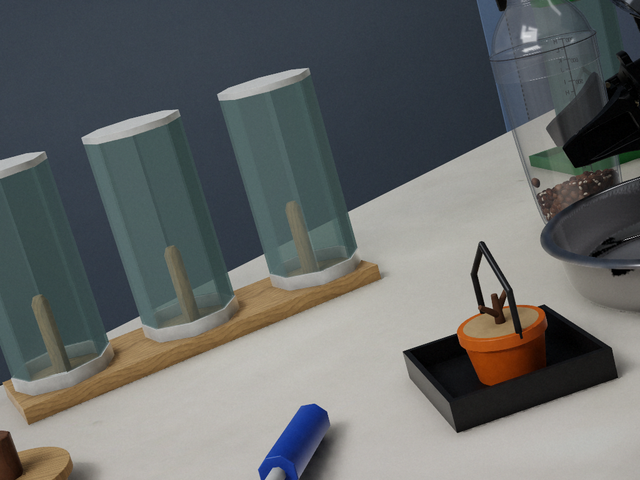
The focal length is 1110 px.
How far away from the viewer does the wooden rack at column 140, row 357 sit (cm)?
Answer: 91.2 centimetres
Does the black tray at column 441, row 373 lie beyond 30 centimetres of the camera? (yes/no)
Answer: Yes
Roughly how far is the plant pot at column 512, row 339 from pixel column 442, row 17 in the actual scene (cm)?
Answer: 126.2 centimetres
